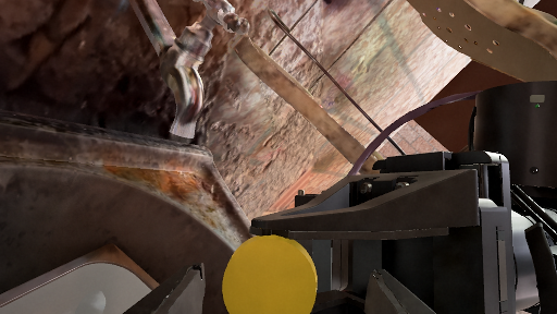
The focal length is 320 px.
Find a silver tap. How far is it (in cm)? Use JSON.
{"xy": [215, 7], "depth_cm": 21.8}
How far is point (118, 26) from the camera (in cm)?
34.3
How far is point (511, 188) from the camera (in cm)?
18.4
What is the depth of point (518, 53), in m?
0.365
